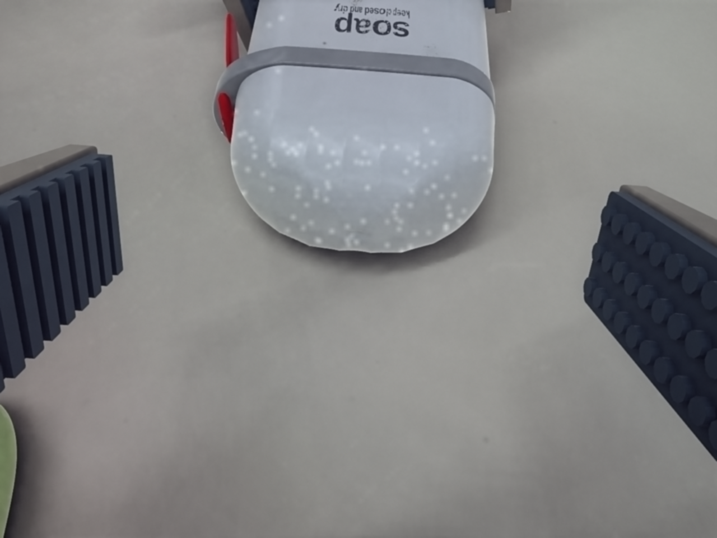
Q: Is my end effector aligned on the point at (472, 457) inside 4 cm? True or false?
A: false
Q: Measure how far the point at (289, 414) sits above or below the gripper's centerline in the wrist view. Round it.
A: 6 cm down
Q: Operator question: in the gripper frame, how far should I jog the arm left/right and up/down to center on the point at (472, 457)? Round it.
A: 3 cm right and 7 cm down
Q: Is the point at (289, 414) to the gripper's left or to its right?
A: left
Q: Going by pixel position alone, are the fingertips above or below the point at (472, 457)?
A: above
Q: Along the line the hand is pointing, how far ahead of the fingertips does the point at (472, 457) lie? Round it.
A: ~1 cm
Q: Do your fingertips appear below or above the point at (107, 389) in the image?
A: above
